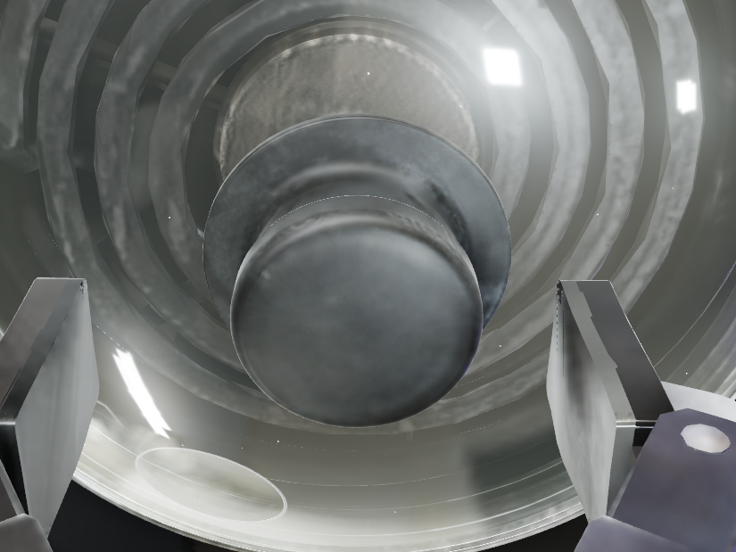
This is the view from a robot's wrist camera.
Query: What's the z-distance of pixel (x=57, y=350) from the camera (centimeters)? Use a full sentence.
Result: The estimated depth of pixel (x=57, y=350) from the camera is 13.1 cm.
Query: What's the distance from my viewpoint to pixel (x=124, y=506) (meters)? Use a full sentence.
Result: Measured from the camera, pixel (x=124, y=506) is 0.235 m away.
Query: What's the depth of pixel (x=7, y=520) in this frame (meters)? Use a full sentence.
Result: The z-distance from the camera to pixel (x=7, y=520) is 0.091 m.
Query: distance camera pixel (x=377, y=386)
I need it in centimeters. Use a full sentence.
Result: Measured from the camera, pixel (x=377, y=386) is 16.6 cm away.
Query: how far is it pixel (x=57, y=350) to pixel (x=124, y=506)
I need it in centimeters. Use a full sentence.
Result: The Euclidean distance from pixel (x=57, y=350) to pixel (x=124, y=506) measures 11.4 cm.
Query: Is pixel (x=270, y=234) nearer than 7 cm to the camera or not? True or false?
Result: False.
